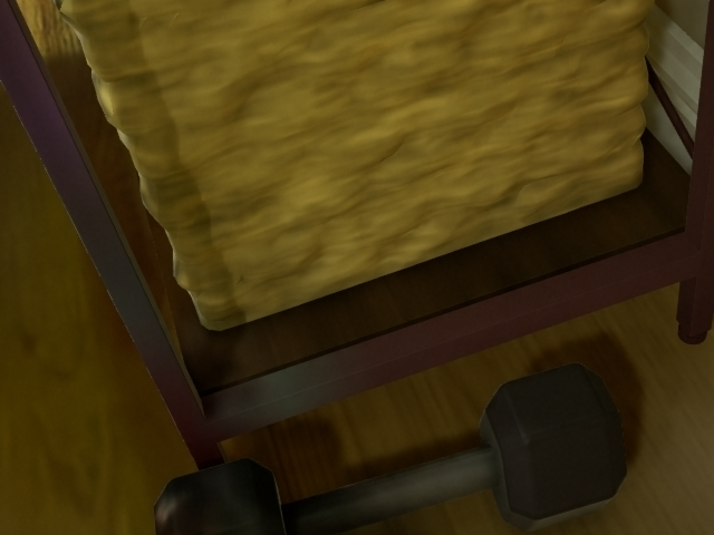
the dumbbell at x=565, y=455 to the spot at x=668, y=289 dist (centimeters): 20.2
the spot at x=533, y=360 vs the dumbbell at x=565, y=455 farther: spot at x=533, y=360
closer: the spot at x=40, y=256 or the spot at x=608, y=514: spot at x=608, y=514
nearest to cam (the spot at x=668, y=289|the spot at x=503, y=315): spot at x=503, y=315
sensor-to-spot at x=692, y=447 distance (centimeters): 58.9
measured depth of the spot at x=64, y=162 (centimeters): 40.8
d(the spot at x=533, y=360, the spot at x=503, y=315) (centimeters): 10.0
